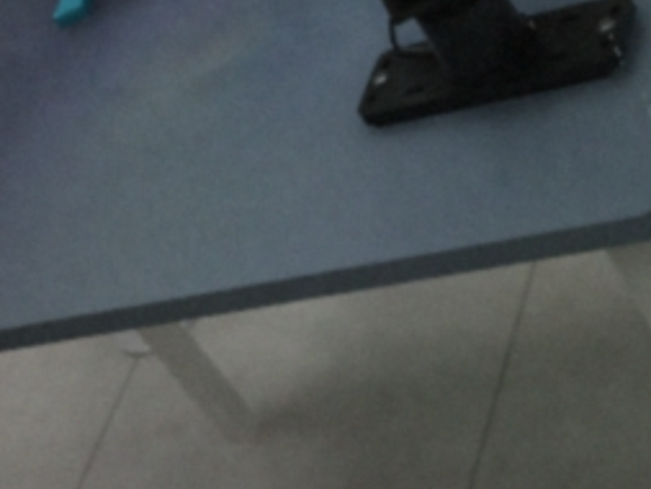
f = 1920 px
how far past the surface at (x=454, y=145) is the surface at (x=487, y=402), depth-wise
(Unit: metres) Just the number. 0.94
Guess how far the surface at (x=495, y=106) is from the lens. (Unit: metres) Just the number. 1.28
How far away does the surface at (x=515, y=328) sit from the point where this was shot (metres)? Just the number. 2.28
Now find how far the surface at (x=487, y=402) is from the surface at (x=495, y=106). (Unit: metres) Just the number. 0.98
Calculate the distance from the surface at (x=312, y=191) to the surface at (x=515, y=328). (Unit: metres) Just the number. 1.00
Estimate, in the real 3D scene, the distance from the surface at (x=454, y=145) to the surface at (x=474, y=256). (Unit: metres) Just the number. 0.11
